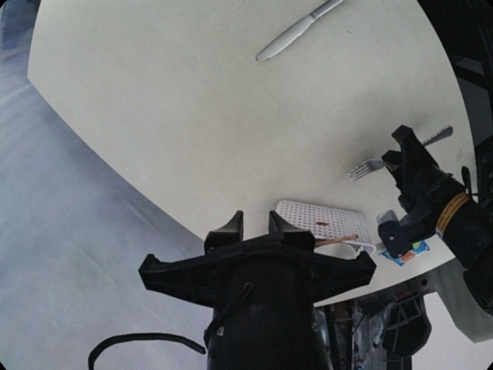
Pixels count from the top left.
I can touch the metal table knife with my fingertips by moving 34mm right, 201mm up and 112mm forward.
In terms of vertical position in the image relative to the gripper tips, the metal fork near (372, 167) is further up.
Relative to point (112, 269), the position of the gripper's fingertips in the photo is higher.
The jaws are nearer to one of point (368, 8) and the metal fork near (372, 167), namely the metal fork near (372, 167).
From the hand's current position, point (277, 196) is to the right.
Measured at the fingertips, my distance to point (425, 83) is 329mm.
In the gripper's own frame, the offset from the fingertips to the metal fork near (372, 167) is 197mm right, 30mm up and 108mm forward.
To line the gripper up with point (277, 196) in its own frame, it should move 53mm right and 61mm down.
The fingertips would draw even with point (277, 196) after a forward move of 202mm.
